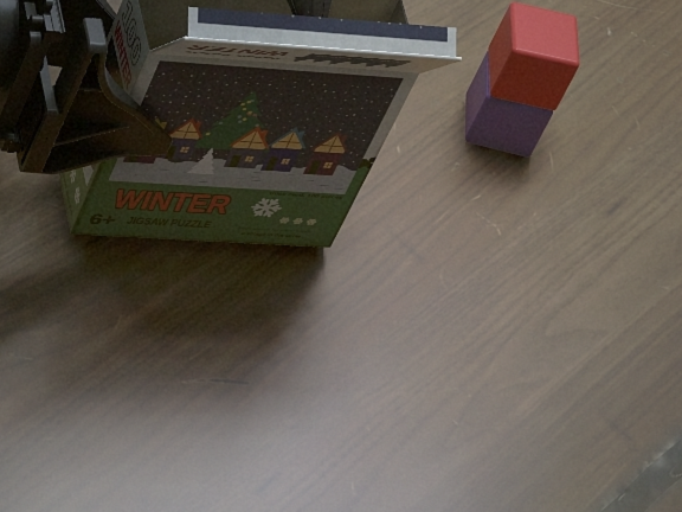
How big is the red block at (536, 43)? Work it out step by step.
True size ≈ 5.7 cm
Edges: (523, 104), (544, 8)
Size in pixels = sqrt((544 - 523)^2 + (104 - 8)^2) = 98 px
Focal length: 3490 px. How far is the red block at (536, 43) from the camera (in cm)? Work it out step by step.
Distance from the camera = focal length * true size / size in pixels = 3490 * 5.7 / 98 = 203.0 cm
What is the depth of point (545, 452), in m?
1.917
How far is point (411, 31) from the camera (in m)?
1.792
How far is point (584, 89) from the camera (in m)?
2.114
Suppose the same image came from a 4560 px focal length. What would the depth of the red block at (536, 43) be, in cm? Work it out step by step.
Distance from the camera = focal length * true size / size in pixels = 4560 * 5.7 / 98 = 265.2 cm
